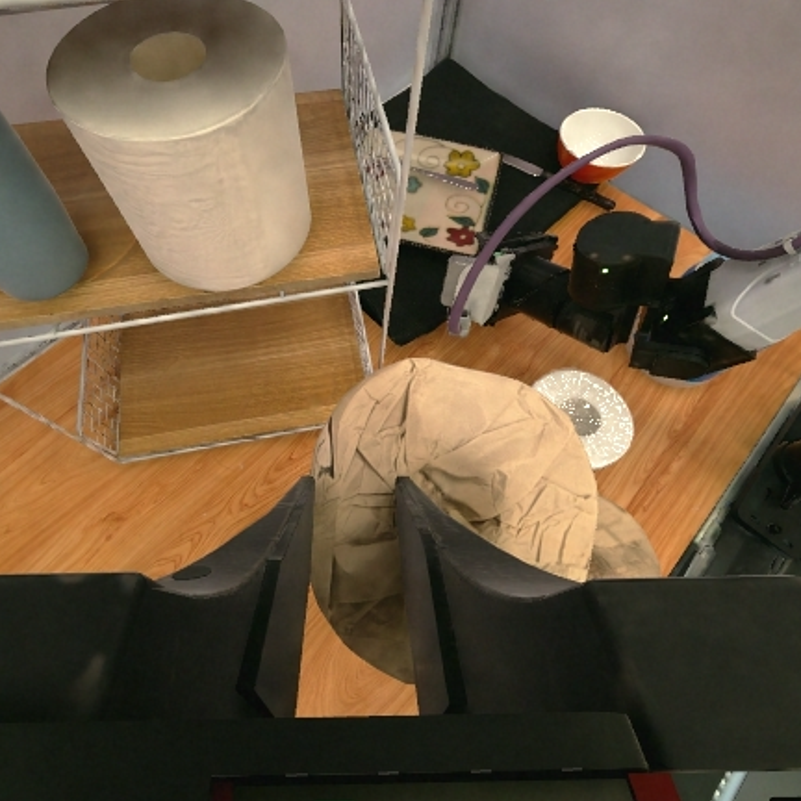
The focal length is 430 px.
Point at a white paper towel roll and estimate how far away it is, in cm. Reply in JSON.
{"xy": [154, 114], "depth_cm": 18.5}
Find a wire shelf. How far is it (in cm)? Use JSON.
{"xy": [271, 353], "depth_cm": 53.0}
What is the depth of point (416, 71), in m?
0.17
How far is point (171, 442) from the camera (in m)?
0.49
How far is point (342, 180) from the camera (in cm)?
30.8
